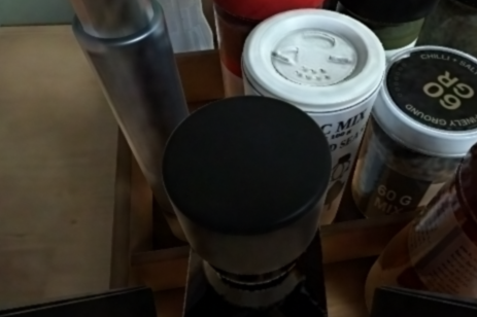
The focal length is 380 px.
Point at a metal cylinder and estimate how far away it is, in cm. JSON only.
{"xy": [116, 45], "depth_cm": 10.1}
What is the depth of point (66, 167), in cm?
24.9
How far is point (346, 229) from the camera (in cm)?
17.3
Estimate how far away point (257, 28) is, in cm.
14.0
